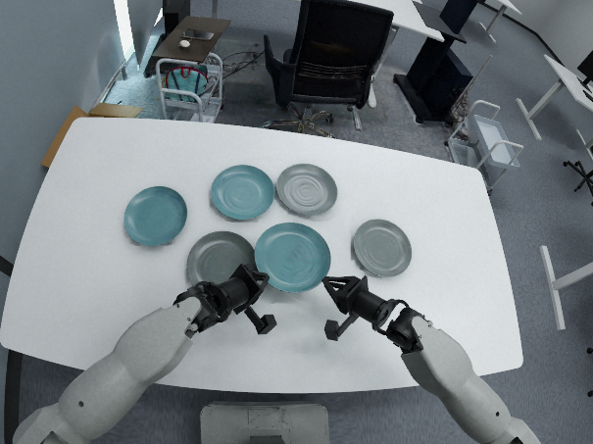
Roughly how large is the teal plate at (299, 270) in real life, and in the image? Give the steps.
True size ≈ 18.4 cm
Opposite edges: (254, 257), (331, 257)
Apparent size = 331 - 254 = 77 px
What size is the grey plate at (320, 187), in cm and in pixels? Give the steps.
True size ≈ 18.3 cm
Opposite edges: (276, 189), (336, 189)
Apparent size = 336 - 276 = 60 px
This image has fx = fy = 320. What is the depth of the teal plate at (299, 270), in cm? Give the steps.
Distance from the camera = focal length * true size / apparent size = 320 * 18.4 / 77 = 76.5 cm
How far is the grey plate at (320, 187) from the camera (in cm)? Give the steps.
Distance from the camera = focal length * true size / apparent size = 320 * 18.3 / 60 = 97.6 cm
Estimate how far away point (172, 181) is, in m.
0.845
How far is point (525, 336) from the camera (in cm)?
182.5
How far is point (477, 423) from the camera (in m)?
0.511
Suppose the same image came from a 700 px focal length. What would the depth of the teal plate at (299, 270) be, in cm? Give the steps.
Distance from the camera = focal length * true size / apparent size = 700 * 18.4 / 77 = 167.3 cm
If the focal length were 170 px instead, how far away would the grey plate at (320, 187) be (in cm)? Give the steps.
Distance from the camera = focal length * true size / apparent size = 170 * 18.3 / 60 = 51.9 cm
